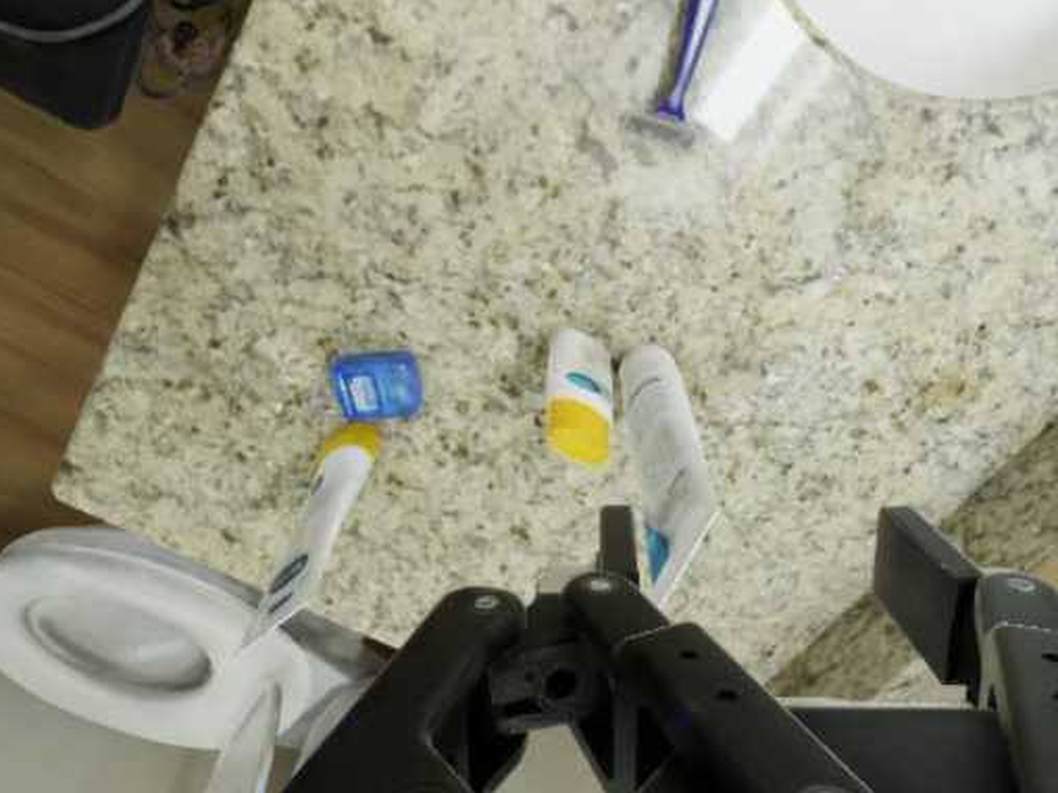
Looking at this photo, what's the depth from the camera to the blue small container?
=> about 18.0 in
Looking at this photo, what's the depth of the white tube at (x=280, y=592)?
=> about 14.9 in
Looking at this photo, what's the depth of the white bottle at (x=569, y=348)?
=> about 17.1 in
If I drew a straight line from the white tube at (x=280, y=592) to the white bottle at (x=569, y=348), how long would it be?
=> about 8.1 in
